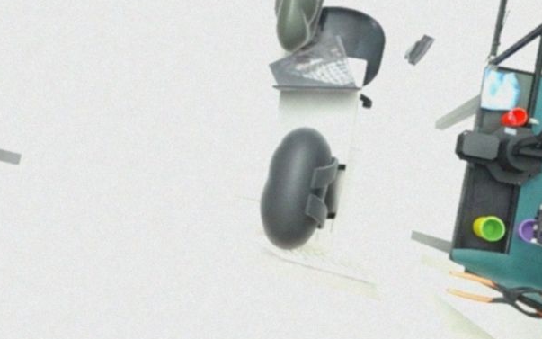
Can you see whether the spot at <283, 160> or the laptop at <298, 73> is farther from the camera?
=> laptop at <298, 73>
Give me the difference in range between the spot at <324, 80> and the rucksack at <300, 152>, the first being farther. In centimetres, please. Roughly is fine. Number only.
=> 37
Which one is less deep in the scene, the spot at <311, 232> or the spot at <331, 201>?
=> spot at <311, 232>
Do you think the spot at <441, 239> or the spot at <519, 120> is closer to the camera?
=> spot at <519, 120>
